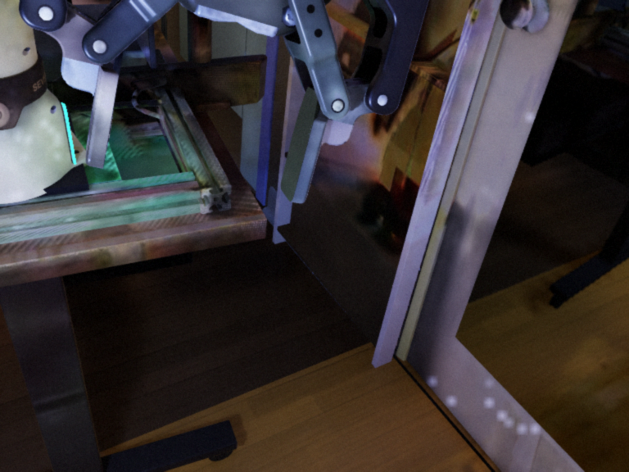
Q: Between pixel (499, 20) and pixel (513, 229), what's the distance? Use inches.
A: 15 inches
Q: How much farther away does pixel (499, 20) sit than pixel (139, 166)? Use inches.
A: 7 inches
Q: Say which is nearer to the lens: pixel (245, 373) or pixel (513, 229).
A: pixel (513, 229)
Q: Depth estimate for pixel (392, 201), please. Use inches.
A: 54 inches
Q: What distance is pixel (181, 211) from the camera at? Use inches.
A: 30 inches
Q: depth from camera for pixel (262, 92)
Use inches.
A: 41 inches
